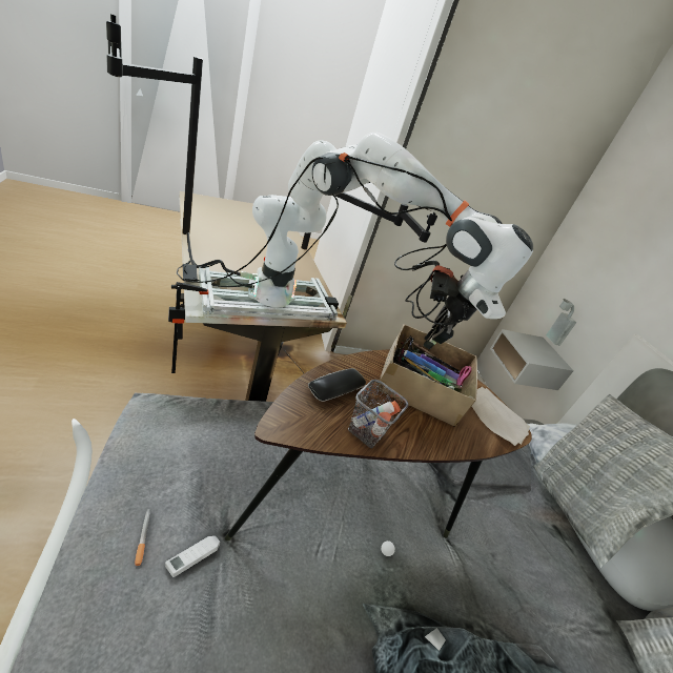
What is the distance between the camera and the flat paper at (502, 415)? 112.2 centimeters
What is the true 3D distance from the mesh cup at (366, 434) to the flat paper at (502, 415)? 47.2 centimeters
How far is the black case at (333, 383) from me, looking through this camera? 96.6 centimeters
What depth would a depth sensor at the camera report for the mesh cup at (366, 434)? 87.6 centimeters
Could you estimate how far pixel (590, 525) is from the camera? 123.7 centimeters
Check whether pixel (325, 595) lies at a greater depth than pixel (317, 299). no
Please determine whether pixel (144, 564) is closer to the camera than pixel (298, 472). yes
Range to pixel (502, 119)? 199.8 centimeters
